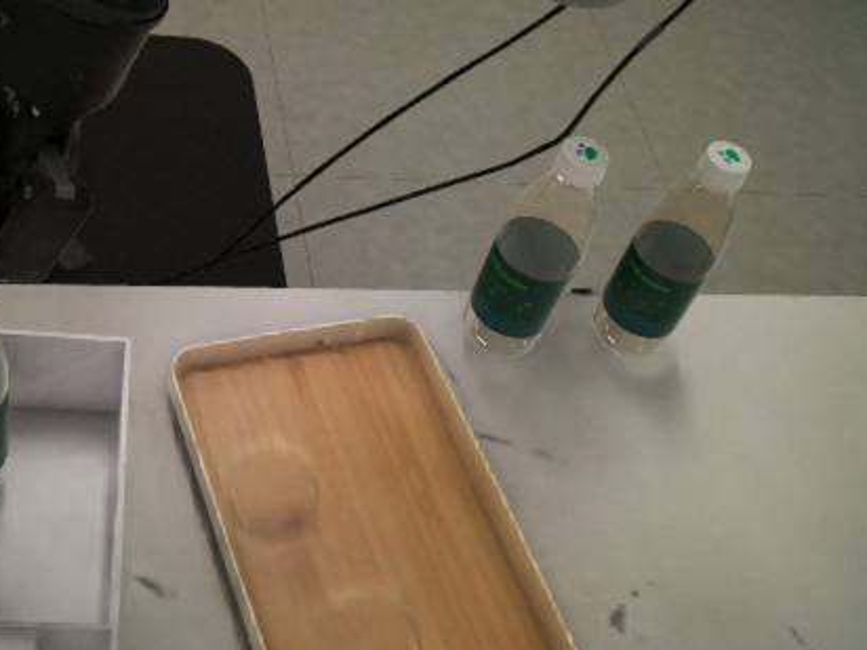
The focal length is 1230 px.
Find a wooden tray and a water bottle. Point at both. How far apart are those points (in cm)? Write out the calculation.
Wooden tray: at (350, 537), depth: about 78.7 cm
Water bottle: at (554, 247), depth: about 81.6 cm
Offset across the image: about 23.2 cm
Depth offset = 81.6 - 78.7 = 2.9 cm
Distance = sqrt(offset across the image^2 + depth offset^2) = sqrt(23.2^2 + 2.9^2) = 23.4 cm
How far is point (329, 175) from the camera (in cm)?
178.6
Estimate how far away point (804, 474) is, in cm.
90.3
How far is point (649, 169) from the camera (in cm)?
193.9
